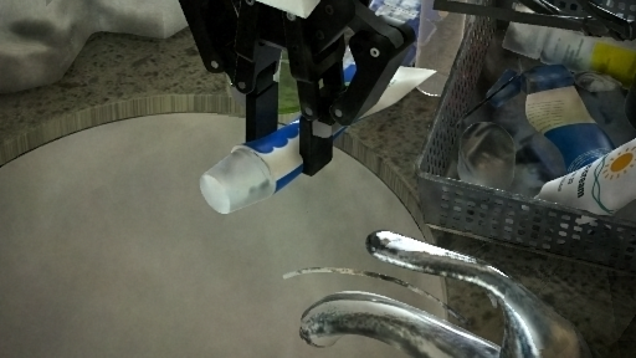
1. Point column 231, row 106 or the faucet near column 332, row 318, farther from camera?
Point column 231, row 106, it's more distant.
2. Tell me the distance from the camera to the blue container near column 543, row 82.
Looks like 1008 mm.
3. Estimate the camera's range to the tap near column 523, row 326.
Roughly 760 mm from the viewpoint.
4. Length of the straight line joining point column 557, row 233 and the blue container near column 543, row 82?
Straight line: 142 mm.
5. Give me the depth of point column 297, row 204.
It's about 1055 mm away.
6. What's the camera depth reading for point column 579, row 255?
It's 915 mm away.
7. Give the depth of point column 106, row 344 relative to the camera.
Somewhere near 1030 mm.
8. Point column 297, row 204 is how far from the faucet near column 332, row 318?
260 mm or so.
